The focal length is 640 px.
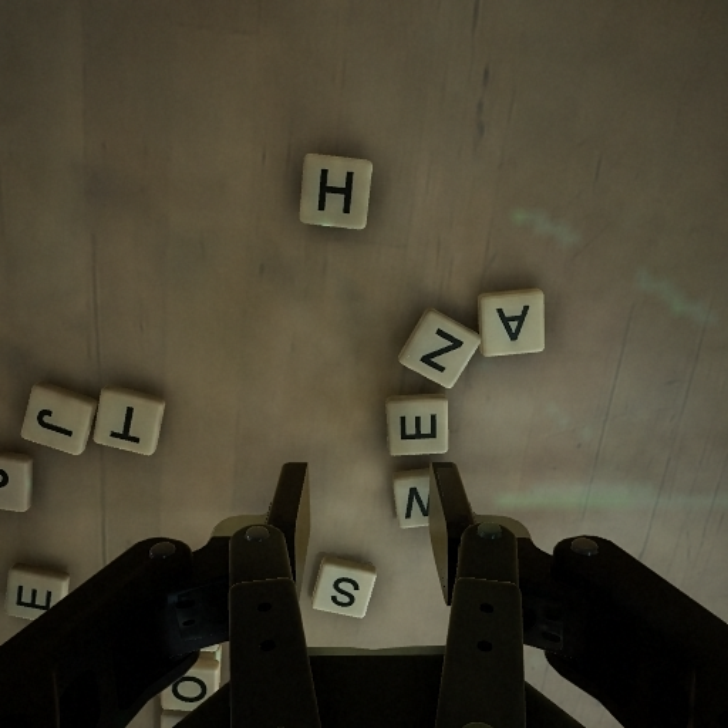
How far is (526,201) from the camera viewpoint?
0.603 ft

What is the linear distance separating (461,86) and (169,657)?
0.158 m

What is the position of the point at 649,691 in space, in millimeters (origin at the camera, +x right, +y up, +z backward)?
(50, -57, -111)

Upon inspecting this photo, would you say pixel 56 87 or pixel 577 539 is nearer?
pixel 577 539

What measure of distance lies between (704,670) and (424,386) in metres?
0.115

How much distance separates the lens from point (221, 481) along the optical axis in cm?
20.9

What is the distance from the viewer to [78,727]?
0.112 meters

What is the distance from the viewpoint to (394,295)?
19.1cm

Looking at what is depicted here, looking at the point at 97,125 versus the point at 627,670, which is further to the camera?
the point at 97,125

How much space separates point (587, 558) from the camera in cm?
12.6

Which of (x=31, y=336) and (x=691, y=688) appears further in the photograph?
(x=31, y=336)

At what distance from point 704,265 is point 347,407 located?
0.116m

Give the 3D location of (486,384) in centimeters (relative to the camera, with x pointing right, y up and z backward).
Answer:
(3.9, -0.6, -20.0)

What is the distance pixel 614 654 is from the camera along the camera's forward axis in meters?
0.132

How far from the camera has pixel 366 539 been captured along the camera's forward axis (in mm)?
216

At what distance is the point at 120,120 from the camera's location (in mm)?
176

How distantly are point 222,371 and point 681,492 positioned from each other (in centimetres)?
15.6
